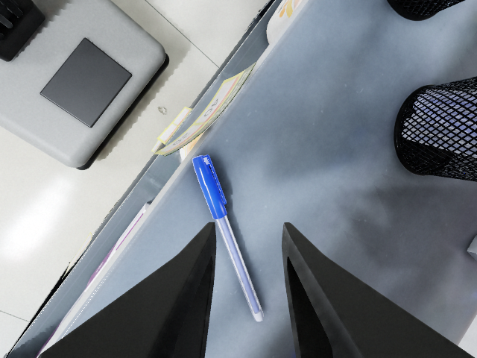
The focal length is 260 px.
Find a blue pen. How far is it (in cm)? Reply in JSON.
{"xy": [256, 310], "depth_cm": 20.1}
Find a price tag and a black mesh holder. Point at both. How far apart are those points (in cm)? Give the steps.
Price tag: pixel (223, 103), depth ≈ 20.9 cm
Black mesh holder: pixel (411, 162), depth ≈ 22.8 cm
Difference across the image ≈ 17.1 cm
Depth difference = 22.8 - 20.9 = 1.9 cm
Distance = sqrt(difference across the image^2 + depth difference^2) = sqrt(17.1^2 + 1.9^2) = 17.2 cm
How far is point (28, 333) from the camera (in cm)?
50.3
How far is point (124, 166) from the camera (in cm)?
98.2
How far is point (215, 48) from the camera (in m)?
1.027
